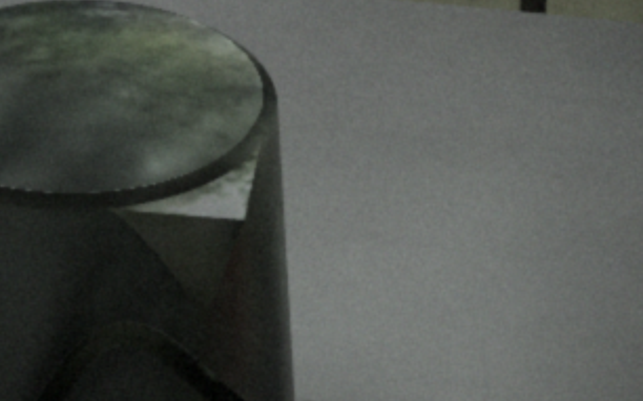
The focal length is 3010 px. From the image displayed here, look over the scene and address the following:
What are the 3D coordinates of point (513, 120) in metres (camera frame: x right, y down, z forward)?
(0.087, -0.036, 1.364)

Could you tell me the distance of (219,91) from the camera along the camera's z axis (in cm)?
88.0

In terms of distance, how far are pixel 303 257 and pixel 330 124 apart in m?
0.107

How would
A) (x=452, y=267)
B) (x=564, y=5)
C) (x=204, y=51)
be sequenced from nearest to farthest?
(x=204, y=51) < (x=452, y=267) < (x=564, y=5)

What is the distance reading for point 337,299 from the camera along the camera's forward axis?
124.1 cm

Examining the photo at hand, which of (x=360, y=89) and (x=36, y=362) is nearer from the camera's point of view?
(x=36, y=362)

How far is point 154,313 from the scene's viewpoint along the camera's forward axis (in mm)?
855

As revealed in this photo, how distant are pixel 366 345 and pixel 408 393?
0.036 meters

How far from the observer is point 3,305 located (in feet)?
2.787

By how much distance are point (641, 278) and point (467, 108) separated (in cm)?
14.9

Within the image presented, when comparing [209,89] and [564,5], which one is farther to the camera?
[564,5]

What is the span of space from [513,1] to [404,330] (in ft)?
7.070

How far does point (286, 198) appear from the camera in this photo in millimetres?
1304

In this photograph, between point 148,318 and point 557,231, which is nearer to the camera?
point 148,318

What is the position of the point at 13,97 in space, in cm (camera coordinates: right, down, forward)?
(-8.9, -3.0, 86.9)

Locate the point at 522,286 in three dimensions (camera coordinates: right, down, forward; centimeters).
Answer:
(8.3, 3.6, 125.3)

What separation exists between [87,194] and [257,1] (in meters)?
0.623

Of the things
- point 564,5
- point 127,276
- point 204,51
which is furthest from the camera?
point 564,5

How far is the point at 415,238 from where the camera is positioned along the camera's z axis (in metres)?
1.281

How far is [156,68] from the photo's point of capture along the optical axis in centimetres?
88.7

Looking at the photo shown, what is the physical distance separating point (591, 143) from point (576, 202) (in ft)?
0.163

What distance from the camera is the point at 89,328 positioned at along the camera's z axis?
0.851 m

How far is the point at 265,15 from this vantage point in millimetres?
1437
